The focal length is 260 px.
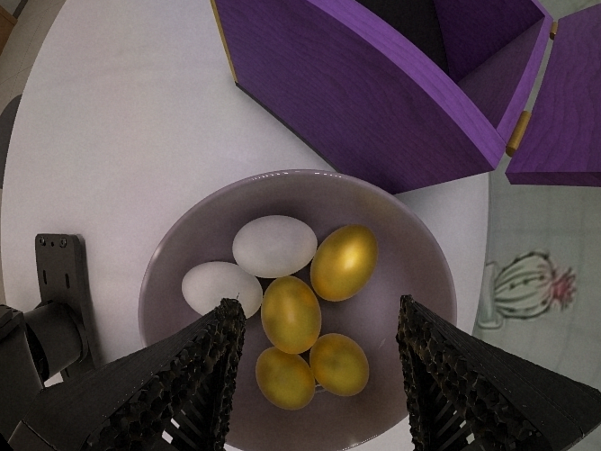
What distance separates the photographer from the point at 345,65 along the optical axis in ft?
0.29

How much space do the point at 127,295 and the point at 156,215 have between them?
8.3 centimetres

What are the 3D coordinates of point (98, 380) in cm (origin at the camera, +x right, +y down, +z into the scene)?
(-4.1, 3.2, 3.6)

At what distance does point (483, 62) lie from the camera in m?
0.16

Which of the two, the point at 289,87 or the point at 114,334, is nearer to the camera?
the point at 289,87

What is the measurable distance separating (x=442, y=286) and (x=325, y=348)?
9.4cm

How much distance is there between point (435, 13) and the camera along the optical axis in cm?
15.1

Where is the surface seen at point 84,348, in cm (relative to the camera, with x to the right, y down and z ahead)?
(-21.1, 12.2, 17.5)

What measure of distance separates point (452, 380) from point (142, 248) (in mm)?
237

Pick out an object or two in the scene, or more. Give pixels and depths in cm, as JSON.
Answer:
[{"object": "white egg", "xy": [255, 248], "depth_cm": 16.3}, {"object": "gold egg", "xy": [289, 322], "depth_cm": 16.4}]

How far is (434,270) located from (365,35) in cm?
14.8

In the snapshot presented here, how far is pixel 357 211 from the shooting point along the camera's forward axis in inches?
7.29

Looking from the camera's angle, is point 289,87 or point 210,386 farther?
point 289,87

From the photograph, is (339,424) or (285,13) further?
(339,424)

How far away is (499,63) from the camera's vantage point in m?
0.11

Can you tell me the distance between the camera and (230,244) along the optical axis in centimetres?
20.2

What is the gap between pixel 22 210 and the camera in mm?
191

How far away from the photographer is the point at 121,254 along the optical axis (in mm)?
203
